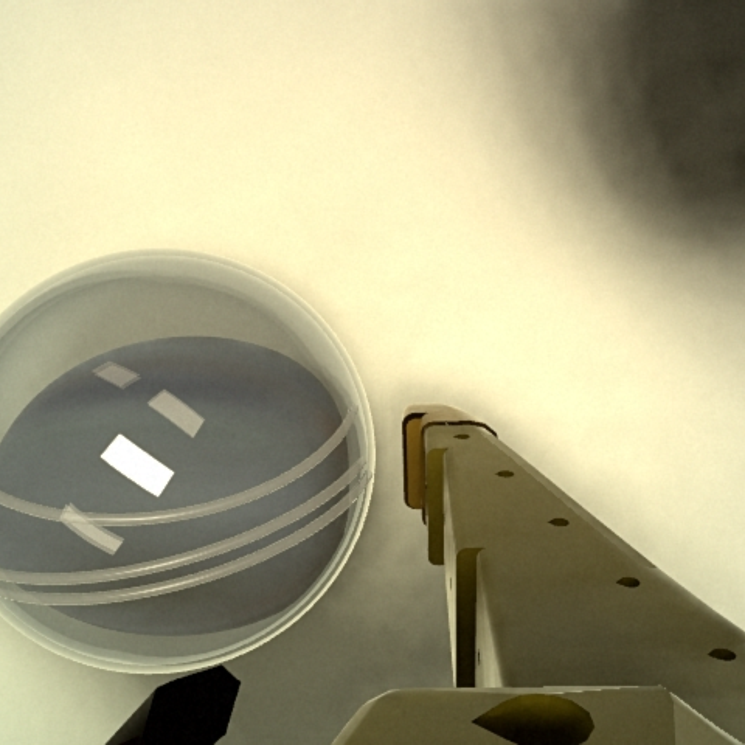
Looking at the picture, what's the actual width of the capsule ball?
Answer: 0.045 m
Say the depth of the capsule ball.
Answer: 0.081 m
